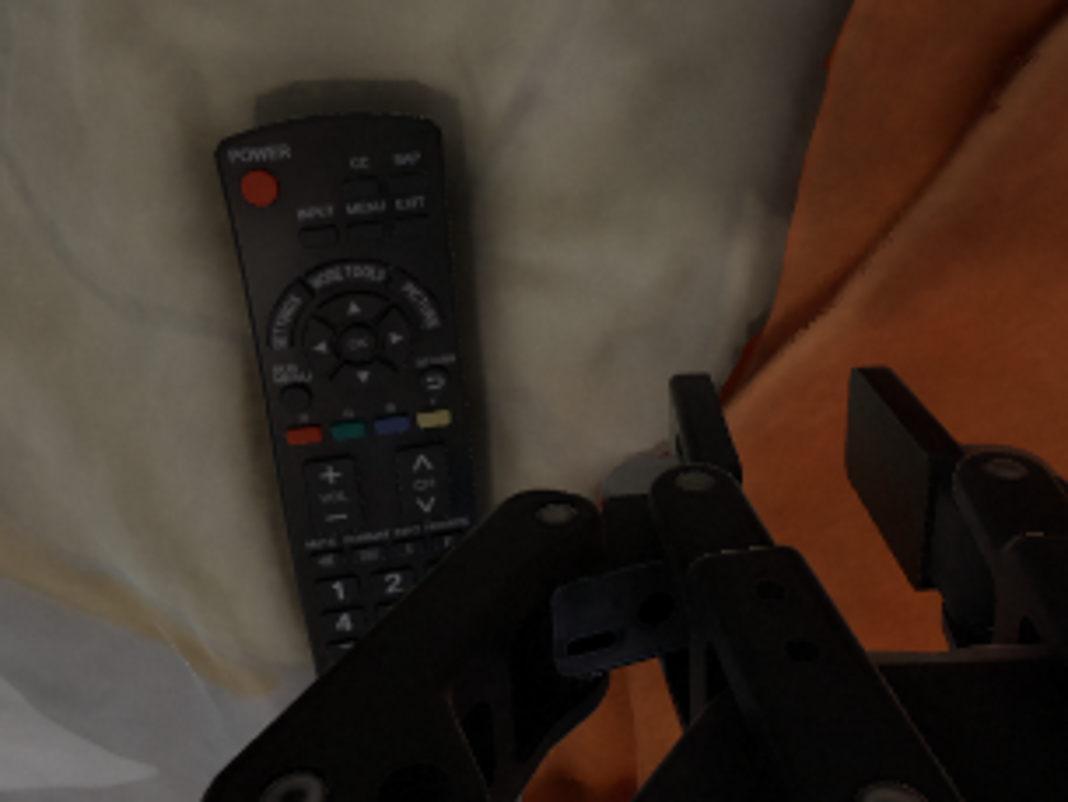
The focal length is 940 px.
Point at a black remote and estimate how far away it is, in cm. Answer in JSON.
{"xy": [376, 432], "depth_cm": 23.4}
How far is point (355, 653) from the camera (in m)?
0.093
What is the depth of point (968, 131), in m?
0.179
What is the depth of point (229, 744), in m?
0.291
